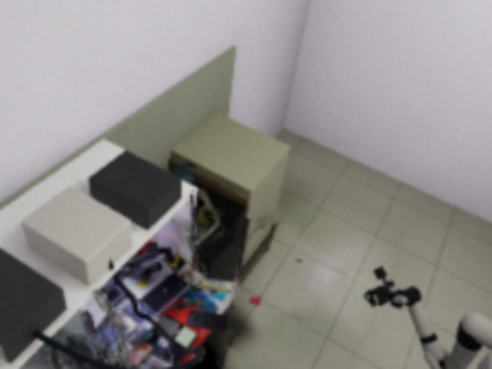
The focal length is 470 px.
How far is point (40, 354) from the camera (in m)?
1.665
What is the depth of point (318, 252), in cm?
326.0
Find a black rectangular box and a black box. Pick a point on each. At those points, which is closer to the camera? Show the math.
Black rectangular box: pixel (127, 195), depth ~ 157.5 cm
Black box: pixel (22, 298), depth ~ 124.9 cm
Compare the depths: 124.9 < 157.5
Closer: black box
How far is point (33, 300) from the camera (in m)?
1.249
